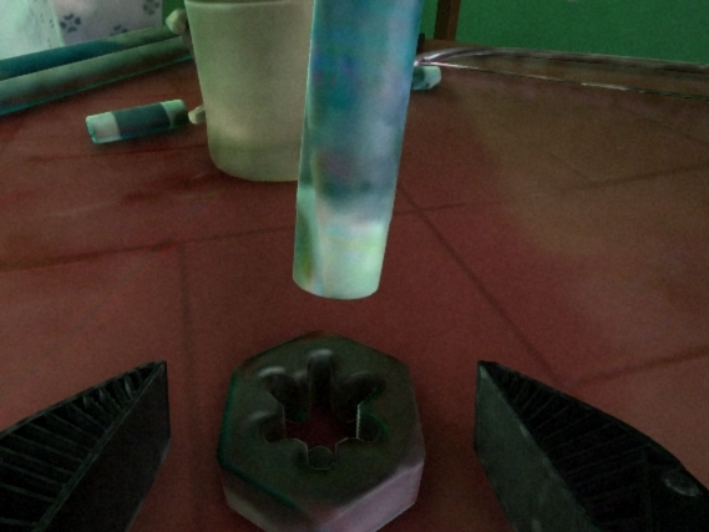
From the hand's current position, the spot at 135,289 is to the left.
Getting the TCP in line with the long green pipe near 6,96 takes 259 mm left and 103 mm up.
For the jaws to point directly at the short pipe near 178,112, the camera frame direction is up.
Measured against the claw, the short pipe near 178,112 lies left.
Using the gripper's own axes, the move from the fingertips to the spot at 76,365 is 89 mm left, 10 mm down and 27 mm forward.
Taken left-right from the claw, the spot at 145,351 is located 67 mm left.
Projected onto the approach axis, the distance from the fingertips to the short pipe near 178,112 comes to 236 mm.
